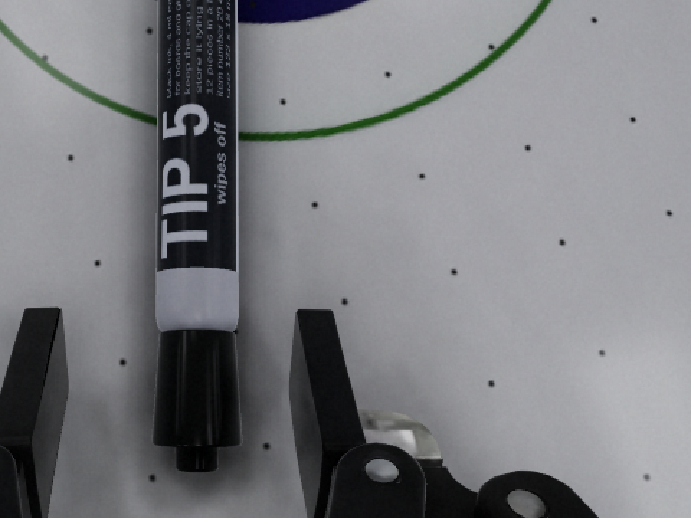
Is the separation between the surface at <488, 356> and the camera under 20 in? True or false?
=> True.
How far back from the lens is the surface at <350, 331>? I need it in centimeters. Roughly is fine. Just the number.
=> 18
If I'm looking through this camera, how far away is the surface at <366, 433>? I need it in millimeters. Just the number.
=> 127
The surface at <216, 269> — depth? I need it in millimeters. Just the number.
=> 156
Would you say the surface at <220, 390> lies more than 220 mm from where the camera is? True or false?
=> False.
